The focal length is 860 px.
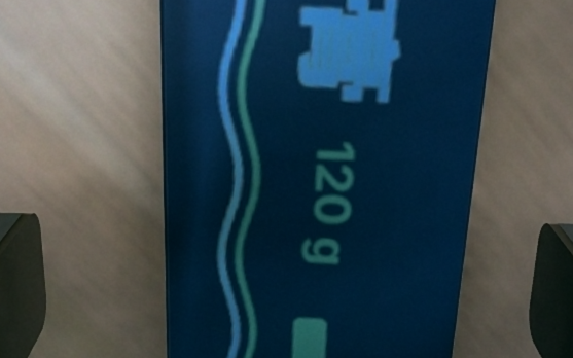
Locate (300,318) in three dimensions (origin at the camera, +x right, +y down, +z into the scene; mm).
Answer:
(3, 25, 153)

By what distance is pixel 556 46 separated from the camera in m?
0.175

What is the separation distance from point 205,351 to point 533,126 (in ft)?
0.272

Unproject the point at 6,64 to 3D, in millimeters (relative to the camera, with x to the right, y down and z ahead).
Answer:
(-59, -24, 180)

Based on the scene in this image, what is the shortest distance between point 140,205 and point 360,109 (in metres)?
0.070

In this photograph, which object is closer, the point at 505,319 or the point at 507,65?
the point at 507,65

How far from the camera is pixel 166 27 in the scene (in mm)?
135

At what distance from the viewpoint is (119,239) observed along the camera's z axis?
19.4cm

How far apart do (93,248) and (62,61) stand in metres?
0.043

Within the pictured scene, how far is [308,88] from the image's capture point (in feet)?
0.453

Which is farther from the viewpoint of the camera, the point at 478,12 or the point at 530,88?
the point at 530,88

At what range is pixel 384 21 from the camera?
5.27 inches

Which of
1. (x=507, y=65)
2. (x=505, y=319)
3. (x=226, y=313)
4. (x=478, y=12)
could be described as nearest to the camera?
(x=478, y=12)

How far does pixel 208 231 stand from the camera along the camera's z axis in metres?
0.147

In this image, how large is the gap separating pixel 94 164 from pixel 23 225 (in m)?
0.052

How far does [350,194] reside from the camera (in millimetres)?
144

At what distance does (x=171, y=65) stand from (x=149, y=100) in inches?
1.81

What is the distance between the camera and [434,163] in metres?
0.142

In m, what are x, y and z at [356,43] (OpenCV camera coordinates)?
(0.011, -0.021, 0.135)

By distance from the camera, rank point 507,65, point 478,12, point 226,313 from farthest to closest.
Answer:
point 507,65 > point 226,313 > point 478,12

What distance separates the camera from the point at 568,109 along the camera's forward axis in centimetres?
17.9

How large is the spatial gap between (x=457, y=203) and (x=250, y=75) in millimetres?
40

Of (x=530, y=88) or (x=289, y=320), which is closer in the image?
(x=289, y=320)
